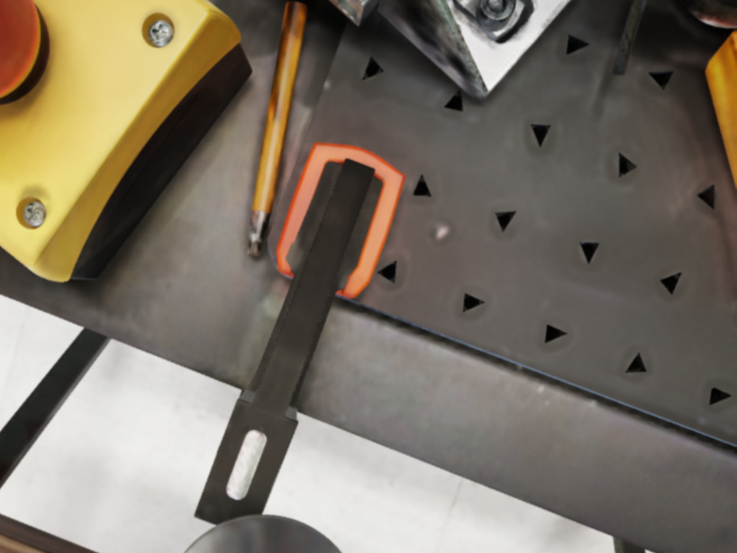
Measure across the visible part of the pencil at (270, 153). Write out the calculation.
Physical size ≈ 7.3 cm
Edge pixels: (253, 256), (297, 1)
Size in pixels = √((297 - 253)² + (256 - 1)²) = 259 px
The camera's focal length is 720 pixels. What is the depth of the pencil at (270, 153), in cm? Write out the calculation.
Distance = focal length × physical size / size in pixels = 720 × 7.3 / 259 = 20.3 cm
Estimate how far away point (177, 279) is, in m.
0.221
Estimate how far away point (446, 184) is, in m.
0.204
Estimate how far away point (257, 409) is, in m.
0.179
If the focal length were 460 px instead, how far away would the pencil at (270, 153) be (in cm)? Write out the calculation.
Distance = focal length × physical size / size in pixels = 460 × 7.3 / 259 = 13.0 cm
